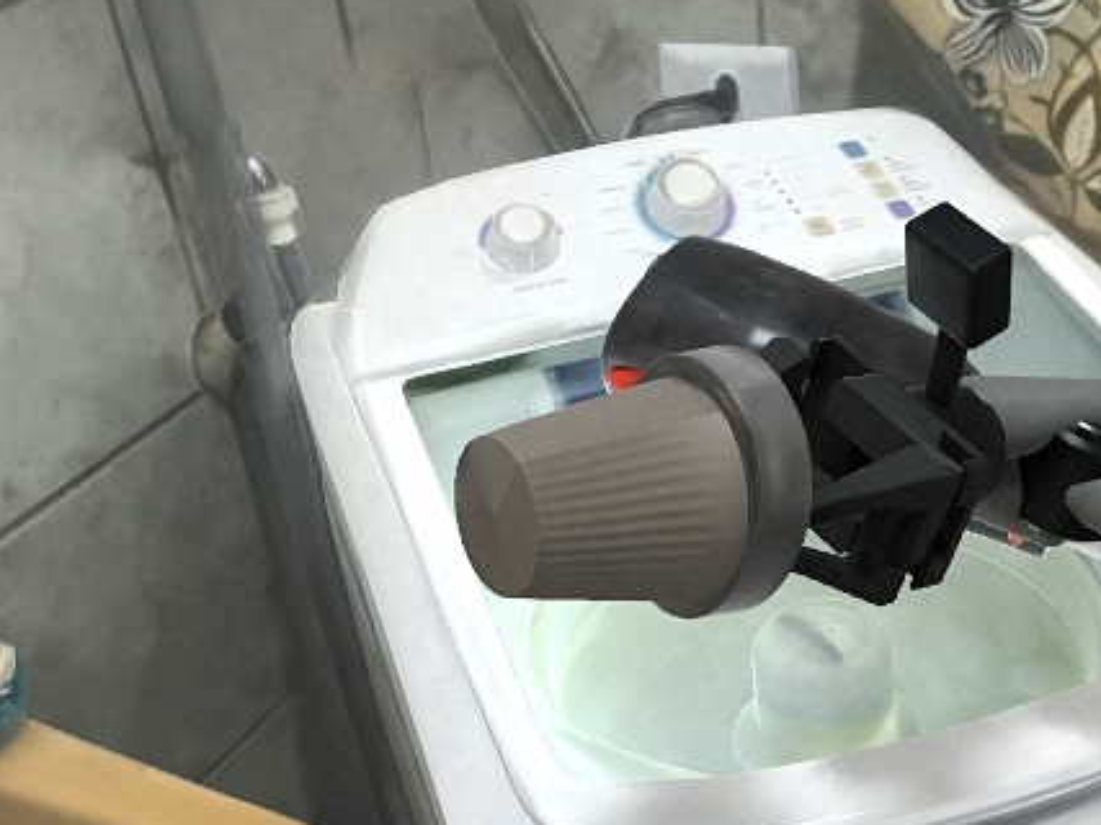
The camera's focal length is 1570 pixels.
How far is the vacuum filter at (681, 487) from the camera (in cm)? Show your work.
Physical span ≈ 12.9 cm
Edges: (459, 532), (811, 462)
Span in pixels = √((811 - 459)² + (532 - 462)²) = 359 px
Depth = focal length × physical span / span in pixels = 1570 × 12.9 / 359 = 56.4 cm
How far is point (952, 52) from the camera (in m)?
1.146
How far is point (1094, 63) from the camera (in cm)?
110.1
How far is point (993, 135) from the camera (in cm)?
117.0
